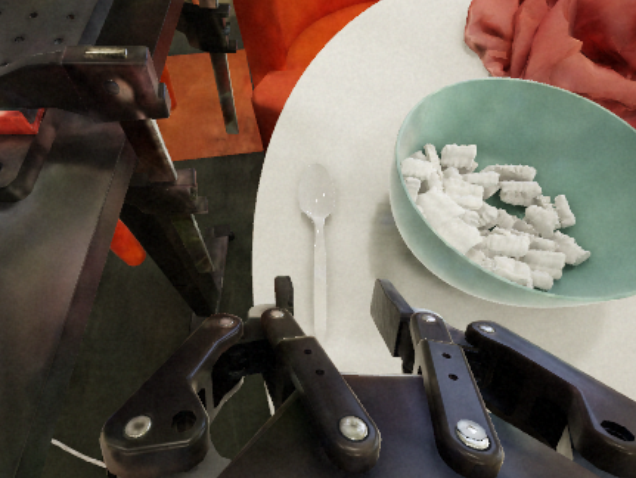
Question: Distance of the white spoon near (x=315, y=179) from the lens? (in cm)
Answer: 28.2

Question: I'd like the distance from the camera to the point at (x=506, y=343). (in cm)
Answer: 11.8

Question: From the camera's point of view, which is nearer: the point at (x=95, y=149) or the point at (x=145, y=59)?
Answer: point at (x=145, y=59)

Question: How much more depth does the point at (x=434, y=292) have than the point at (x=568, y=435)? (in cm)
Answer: 16.2

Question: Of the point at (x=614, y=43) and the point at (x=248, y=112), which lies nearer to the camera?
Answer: point at (x=614, y=43)

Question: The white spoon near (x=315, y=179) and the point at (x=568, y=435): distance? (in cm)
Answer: 22.5

